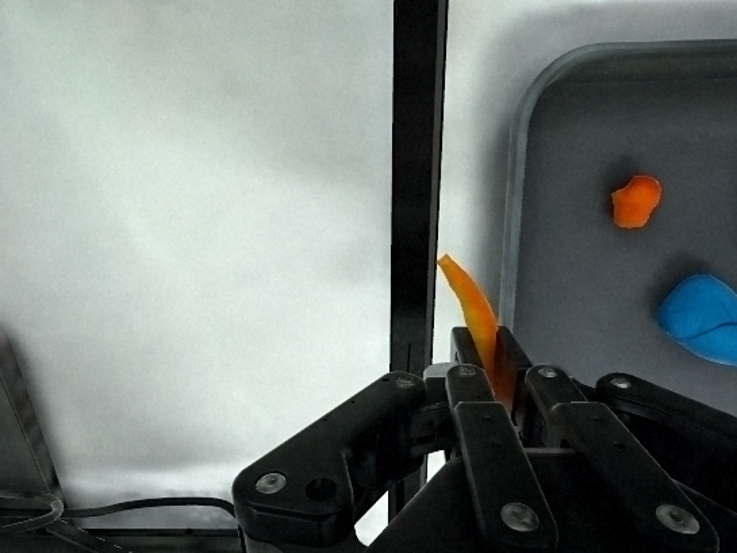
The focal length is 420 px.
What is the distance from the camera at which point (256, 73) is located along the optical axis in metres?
0.200

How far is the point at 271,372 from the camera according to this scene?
9.35 inches

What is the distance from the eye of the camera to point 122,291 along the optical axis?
0.228 meters

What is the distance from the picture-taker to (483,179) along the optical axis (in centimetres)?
19.9

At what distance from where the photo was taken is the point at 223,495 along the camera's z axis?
26.1 centimetres

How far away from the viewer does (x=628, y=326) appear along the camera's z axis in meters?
0.211

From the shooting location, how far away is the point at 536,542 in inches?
2.30

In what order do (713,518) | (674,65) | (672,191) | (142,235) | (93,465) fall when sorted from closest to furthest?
(713,518) → (674,65) → (672,191) → (142,235) → (93,465)

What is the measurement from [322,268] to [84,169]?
11.8 centimetres

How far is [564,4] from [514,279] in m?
0.113

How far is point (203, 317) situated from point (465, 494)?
0.188m

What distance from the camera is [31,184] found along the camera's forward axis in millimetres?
216

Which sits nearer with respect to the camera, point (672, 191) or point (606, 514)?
point (606, 514)

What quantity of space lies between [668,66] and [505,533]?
19.5 cm

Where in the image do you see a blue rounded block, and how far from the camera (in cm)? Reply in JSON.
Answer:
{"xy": [713, 311], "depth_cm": 18.6}

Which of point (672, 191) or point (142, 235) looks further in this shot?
point (142, 235)

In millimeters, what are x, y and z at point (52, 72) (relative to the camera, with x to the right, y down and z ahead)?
(-136, -86, 204)

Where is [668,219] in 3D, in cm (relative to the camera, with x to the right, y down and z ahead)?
(14.5, -2.6, 19.7)
